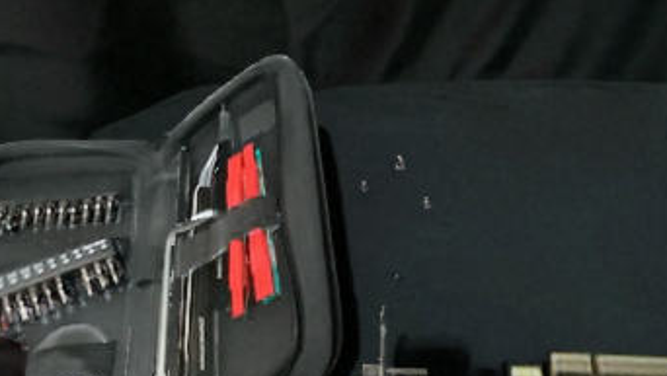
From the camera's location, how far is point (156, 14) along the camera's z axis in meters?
0.30

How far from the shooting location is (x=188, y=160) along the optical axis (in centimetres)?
27.6

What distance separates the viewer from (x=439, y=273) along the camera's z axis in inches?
8.85

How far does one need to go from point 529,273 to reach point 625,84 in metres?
0.16

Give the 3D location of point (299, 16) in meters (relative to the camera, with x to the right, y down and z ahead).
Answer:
(-0.013, -0.091, 0.275)

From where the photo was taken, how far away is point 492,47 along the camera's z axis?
29.6 centimetres

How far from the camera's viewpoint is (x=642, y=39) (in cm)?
27.8

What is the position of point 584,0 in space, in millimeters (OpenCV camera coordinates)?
(150, -105, 259)

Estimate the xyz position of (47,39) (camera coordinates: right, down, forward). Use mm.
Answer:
(-156, -77, 303)

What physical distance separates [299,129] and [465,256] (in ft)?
0.35

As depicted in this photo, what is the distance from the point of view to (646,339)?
0.19 meters

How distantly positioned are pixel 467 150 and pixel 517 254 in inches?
2.96

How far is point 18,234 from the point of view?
0.27m

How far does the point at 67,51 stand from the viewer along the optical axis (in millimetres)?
311

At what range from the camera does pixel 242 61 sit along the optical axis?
315 millimetres

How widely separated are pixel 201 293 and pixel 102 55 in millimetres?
181

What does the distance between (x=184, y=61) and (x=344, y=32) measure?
0.11 meters
